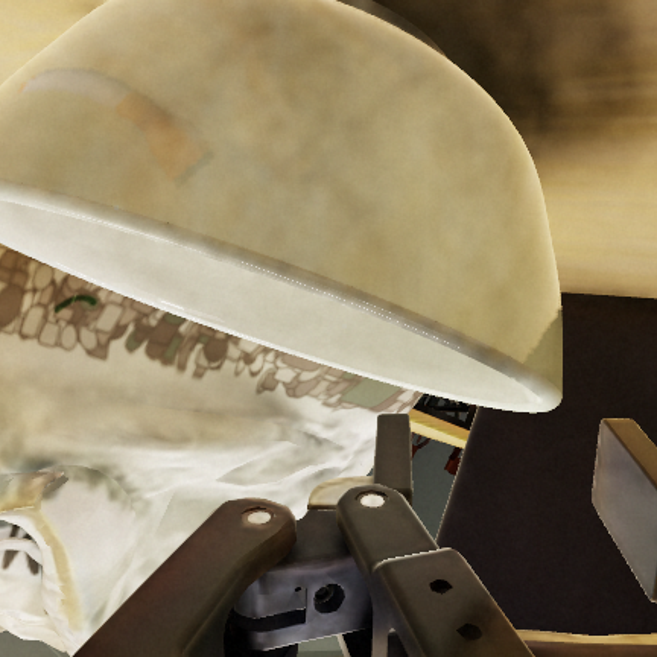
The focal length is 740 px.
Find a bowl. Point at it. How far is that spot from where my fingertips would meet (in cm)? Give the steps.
Where the fingertips would meet: at (500, 450), depth: about 17.0 cm
Bowl: at (184, 139), depth: about 9.8 cm
Forward = object depth - fingertip depth = 9.8 - 17.0 = -7.2 cm
Right of the fingertips: about -5.5 cm
Down from the fingertips: about -5.3 cm
Distance = sqrt(forward^2 + right^2 + down^2) = sqrt((-7.2)^2 + (-5.5)^2 + (-5.3)^2) = 10.5 cm
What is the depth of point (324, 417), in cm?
36.1
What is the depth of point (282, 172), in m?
0.098
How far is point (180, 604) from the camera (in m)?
0.096
